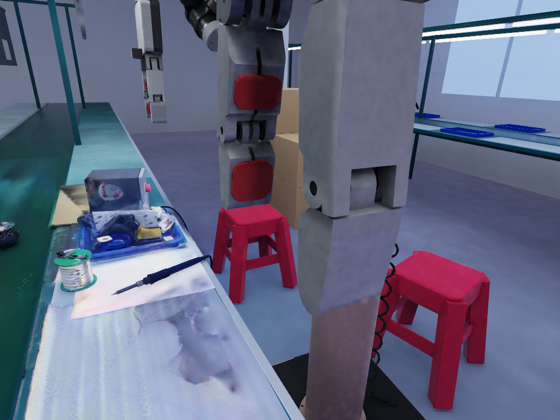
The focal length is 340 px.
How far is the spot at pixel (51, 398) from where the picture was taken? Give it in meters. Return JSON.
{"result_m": 0.468}
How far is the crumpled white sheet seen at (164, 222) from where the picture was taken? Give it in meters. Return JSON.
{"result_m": 0.965}
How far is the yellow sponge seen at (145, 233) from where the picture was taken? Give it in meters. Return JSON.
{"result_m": 0.909}
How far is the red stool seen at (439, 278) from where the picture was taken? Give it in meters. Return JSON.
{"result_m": 1.328}
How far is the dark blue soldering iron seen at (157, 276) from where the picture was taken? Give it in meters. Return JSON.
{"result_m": 0.724}
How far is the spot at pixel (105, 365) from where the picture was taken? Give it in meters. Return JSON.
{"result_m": 0.522}
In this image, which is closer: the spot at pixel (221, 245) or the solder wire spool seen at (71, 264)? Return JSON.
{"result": "solder wire spool seen at (71, 264)"}
